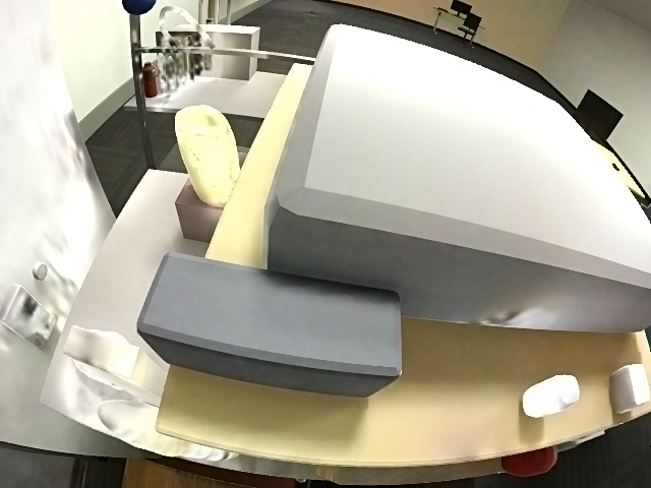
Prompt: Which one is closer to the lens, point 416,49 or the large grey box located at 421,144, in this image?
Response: In the comparison between point 416,49 and the large grey box located at 421,144, the closer to the camera is the large grey box located at 421,144.

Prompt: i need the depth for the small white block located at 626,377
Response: Looking through the camera, the small white block located at 626,377 is about 10.0 centimetres away.

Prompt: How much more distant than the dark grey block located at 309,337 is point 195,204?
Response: Relative to the dark grey block located at 309,337, point 195,204 is further back by 31.8 centimetres.

